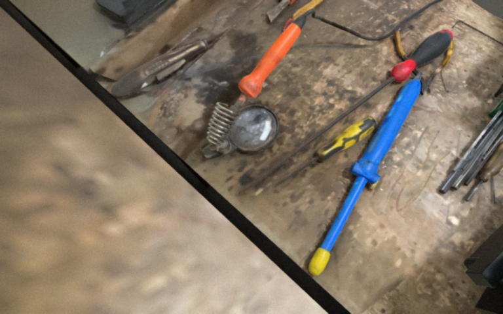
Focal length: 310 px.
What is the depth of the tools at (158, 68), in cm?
53.3
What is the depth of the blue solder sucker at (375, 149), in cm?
45.2
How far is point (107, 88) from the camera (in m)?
0.554
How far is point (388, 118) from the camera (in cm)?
45.2
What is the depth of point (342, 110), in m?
0.486
